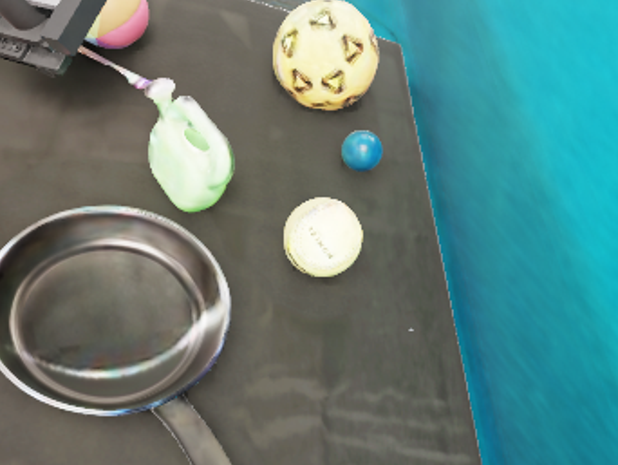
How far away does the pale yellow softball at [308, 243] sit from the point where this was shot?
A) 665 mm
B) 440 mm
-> A
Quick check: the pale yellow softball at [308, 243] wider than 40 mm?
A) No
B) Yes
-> B
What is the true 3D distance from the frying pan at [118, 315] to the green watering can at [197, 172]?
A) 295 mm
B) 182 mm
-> B
